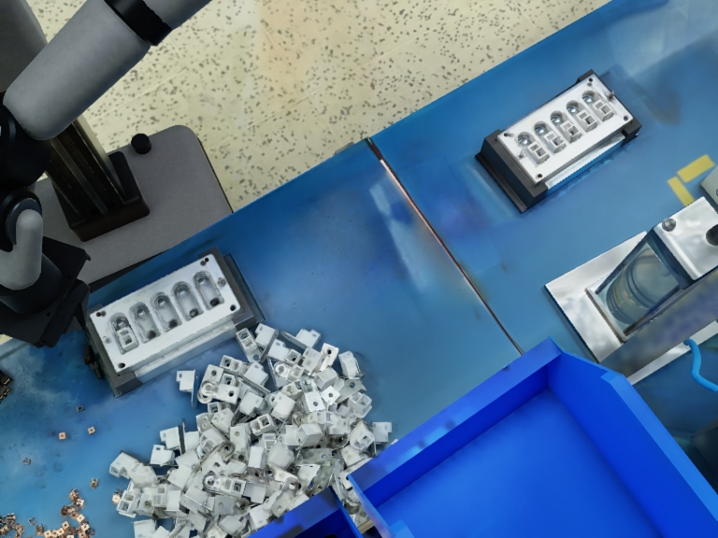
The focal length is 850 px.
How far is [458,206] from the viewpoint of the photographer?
1.100 metres

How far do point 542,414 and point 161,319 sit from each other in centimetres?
47.1

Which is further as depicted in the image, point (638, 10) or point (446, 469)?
point (638, 10)

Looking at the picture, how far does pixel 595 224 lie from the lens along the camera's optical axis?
1.093 meters

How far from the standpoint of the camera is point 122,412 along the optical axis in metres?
1.012

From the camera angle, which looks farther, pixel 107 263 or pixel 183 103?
pixel 183 103

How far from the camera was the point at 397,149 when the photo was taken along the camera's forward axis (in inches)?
44.33

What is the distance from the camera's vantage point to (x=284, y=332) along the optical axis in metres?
1.025

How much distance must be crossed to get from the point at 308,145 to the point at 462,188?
3.423 ft

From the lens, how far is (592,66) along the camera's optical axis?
1169 mm

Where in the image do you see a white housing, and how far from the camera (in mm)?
(189, 382), 1007 mm

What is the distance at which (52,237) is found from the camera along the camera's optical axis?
1.802 meters

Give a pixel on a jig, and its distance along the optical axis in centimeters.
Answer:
(492, 151), 108.7 centimeters

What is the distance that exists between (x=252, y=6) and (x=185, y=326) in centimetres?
146.0

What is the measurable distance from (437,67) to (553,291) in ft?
4.085

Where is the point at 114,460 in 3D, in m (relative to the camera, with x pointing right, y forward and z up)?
(-0.287, 0.994, -0.224)

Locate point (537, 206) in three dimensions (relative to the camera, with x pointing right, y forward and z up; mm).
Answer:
(232, 1101, 81)

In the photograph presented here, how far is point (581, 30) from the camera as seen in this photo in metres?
1.188

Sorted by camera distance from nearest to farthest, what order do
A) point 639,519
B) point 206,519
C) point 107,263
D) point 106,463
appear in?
point 639,519, point 206,519, point 106,463, point 107,263
